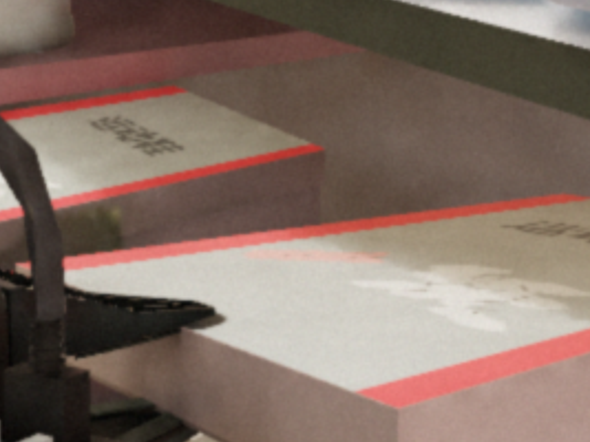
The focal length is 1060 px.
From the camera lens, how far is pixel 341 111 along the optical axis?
1304mm

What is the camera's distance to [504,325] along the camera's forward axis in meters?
0.322

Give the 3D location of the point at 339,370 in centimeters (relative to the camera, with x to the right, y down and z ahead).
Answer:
(1.2, 3.9, 28.1)

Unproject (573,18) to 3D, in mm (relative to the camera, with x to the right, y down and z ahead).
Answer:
(79, -57, 293)

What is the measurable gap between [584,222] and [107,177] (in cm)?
36.8

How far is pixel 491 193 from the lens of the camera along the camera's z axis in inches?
44.42

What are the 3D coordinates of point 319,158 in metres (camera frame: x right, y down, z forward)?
(0.020, -0.049, 0.830)

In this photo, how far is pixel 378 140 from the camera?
125.9 centimetres

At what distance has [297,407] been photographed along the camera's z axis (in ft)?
0.928

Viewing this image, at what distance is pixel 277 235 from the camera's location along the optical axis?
48.4 centimetres

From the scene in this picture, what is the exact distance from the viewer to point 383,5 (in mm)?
317

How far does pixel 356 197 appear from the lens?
1.317 meters

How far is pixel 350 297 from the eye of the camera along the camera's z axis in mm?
362
